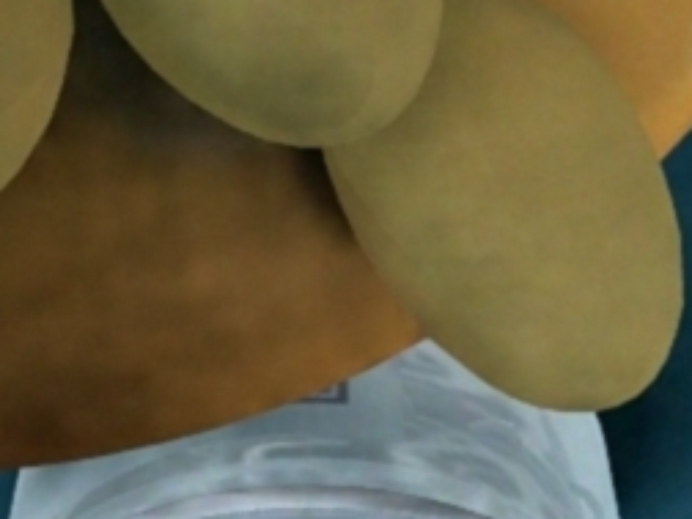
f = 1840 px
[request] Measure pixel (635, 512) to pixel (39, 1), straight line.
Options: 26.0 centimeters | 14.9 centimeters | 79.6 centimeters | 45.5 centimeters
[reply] 14.9 centimeters
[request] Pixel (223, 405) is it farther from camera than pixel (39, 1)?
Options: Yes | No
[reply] Yes
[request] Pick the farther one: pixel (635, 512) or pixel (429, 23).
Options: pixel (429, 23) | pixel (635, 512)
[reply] pixel (635, 512)
